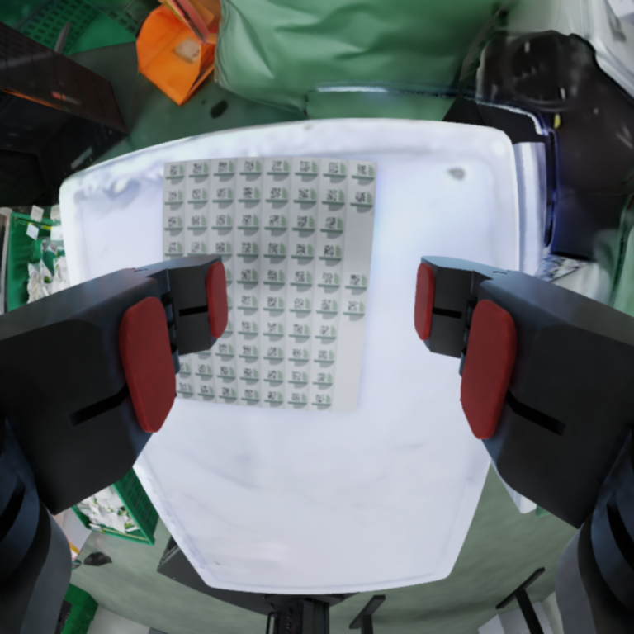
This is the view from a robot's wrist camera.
less depth (the spot at (91, 196) vs the spot at (490, 77)) ... spot at (91, 196)
viewer distance to the spot at (423, 581) (cm) ... 35
depth reading for the spot at (86, 535) (cm) ... 107
spatial distance the spot at (205, 555) to the spot at (86, 535) (cm) ... 153
the spot at (415, 51) distance from viewpoint (cm) ... 37
the spot at (415, 51) to the spot at (423, 581) straight line (cm) ... 84
